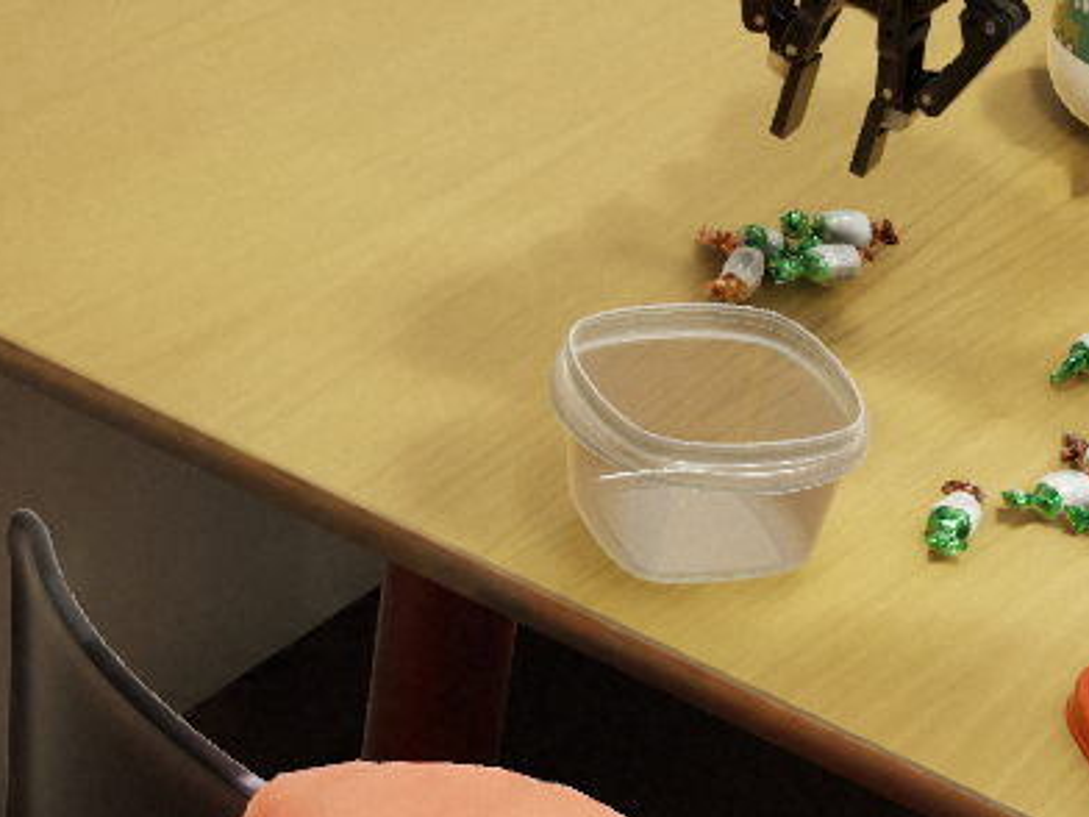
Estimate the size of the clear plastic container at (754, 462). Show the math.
Actual span ~ 12.1 cm
Opposite edges: (567, 454), (869, 426)
Span in pixels = sqrt((869 - 567)**2 + (454 - 426)**2) = 303 px
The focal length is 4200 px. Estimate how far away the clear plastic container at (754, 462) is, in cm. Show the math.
Distance from the camera = focal length * actual span / span in pixels = 4200 * 12.1 / 303 = 167.7 cm
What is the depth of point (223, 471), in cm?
170.2
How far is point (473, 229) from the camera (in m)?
1.884
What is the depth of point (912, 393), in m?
1.823
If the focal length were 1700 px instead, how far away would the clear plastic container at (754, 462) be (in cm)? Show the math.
Distance from the camera = focal length * actual span / span in pixels = 1700 * 12.1 / 303 = 67.9 cm
